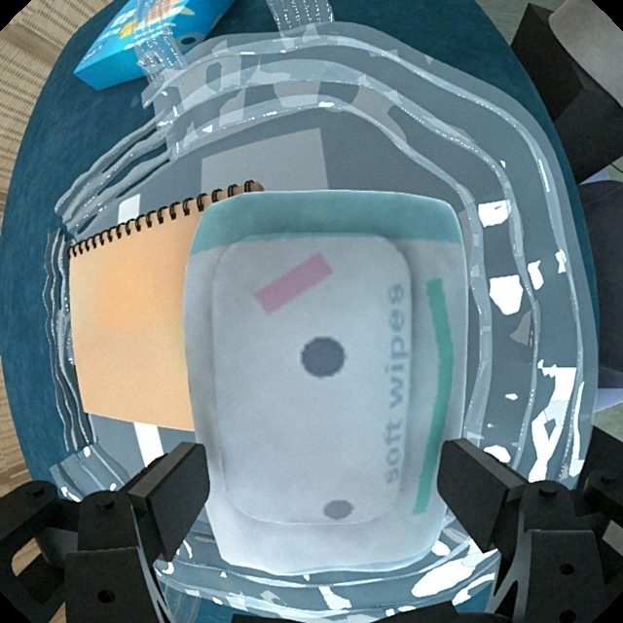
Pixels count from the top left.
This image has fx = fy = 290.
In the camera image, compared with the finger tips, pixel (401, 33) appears higher.
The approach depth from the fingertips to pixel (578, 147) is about 0.10 meters.
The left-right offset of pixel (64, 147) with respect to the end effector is 0.31 meters left.
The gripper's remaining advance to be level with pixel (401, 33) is 0.05 meters.
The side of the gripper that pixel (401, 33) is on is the right.
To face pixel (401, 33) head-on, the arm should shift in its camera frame up.
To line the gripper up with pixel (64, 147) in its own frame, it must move 0.26 meters up.
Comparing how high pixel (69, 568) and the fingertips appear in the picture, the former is lower.
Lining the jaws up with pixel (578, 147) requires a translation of 0.31 meters right and 0.25 meters up.
